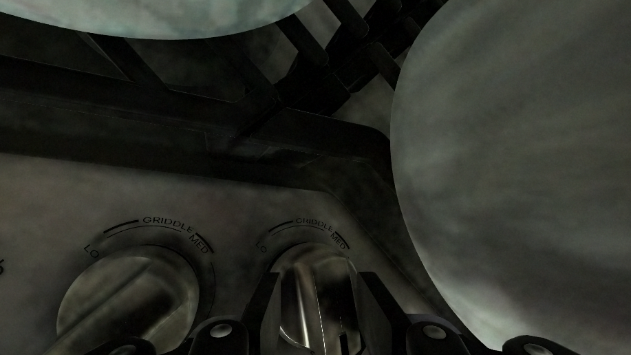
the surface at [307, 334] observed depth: 0.106 m
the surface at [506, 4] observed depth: 0.069 m
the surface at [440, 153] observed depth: 0.083 m
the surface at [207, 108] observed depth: 0.099 m
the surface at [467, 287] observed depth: 0.086 m
